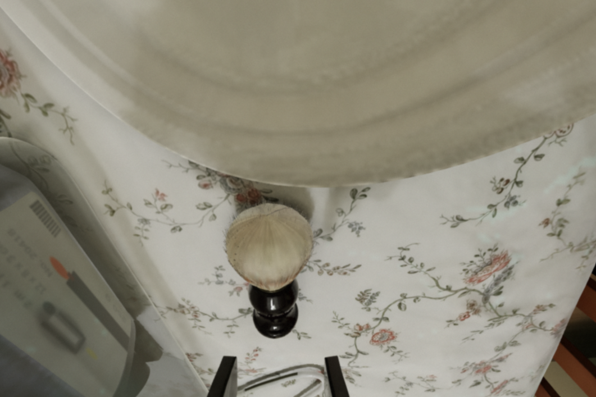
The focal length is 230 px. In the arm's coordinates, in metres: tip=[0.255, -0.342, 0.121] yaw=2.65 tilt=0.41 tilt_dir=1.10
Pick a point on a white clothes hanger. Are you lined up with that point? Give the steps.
White clothes hanger: pixel (260, 386)
Spot straight below the gripper: (283, 304)
Error right in the image ~ -0.035 m
Error up in the image ~ -0.208 m
Image right, in the arm's axes = (cos(yaw), sin(yaw)) = (cos(2.65), sin(2.65)) = (-0.882, 0.472)
Image up, in the arm's axes = (-sin(yaw), cos(yaw)) = (-0.472, -0.882)
Move = error right * image right + error up * image up = -0.035 * (-0.882, 0.472) + (-0.208) * (-0.472, -0.882) = (0.129, 0.167) m
Goal = tip + move = (0.255, -0.342) + (0.129, 0.167) = (0.384, -0.175) m
Length of the move = sqrt(0.129**2 + 0.167**2) = 0.211 m
Lined up (within 0.02 m)? 0.211 >= 0.02, so no
